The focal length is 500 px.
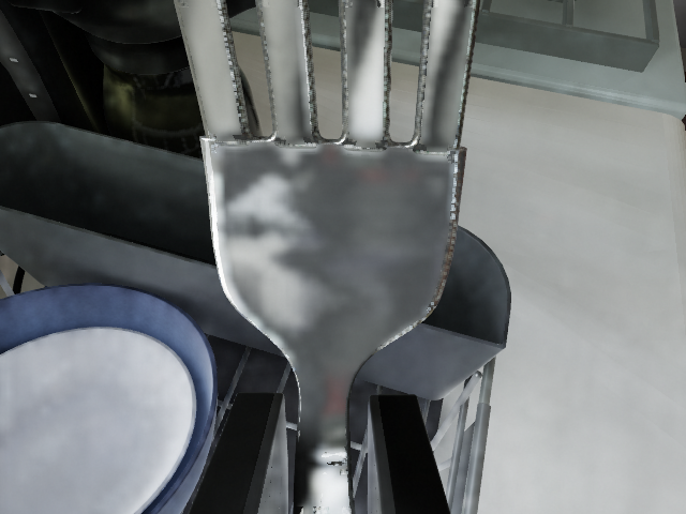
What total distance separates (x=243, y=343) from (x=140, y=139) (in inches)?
6.10

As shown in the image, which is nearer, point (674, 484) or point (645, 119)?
point (674, 484)

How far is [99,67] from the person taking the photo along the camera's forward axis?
374 millimetres

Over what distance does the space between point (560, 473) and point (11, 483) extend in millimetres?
333

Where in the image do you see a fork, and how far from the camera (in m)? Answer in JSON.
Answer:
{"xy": [317, 211], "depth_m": 0.057}

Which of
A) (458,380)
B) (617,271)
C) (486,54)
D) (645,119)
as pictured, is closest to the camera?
(458,380)

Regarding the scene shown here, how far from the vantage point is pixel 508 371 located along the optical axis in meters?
0.383

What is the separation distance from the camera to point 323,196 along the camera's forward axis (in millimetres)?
56

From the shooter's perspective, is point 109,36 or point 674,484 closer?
point 109,36

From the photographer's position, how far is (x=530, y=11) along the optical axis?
2.064 feet

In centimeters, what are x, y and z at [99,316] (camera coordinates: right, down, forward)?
(-14.8, 3.6, 30.4)

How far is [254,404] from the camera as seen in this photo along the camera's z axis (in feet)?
0.220

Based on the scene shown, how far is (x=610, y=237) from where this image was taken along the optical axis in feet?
1.489

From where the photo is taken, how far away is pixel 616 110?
0.546 meters

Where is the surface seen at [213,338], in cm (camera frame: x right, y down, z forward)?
(-9.4, 6.0, 36.6)

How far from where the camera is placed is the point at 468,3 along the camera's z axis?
4.0 cm

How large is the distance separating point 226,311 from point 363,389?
120 millimetres

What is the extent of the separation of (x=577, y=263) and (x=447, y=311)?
0.626 ft
